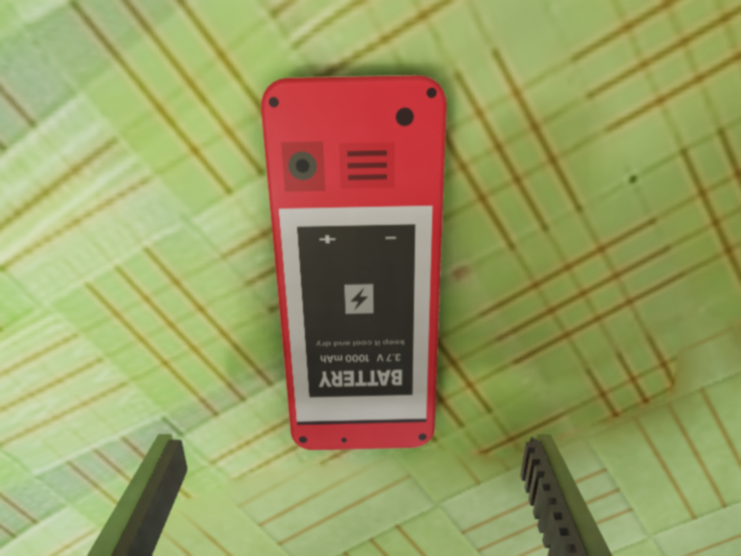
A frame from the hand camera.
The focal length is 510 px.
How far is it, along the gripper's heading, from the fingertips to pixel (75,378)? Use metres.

0.03 m.

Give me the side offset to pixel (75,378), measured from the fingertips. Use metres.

Left by 0.09 m.

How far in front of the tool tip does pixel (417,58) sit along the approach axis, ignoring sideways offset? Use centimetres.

4 cm.

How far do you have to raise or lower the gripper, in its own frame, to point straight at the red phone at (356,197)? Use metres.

Up by 0.06 m.

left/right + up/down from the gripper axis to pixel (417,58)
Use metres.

Right by 0.02 m, up by 0.10 m.

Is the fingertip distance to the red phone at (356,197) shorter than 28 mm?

No.

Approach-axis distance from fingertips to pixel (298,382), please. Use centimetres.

2 cm.

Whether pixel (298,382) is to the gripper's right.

No.

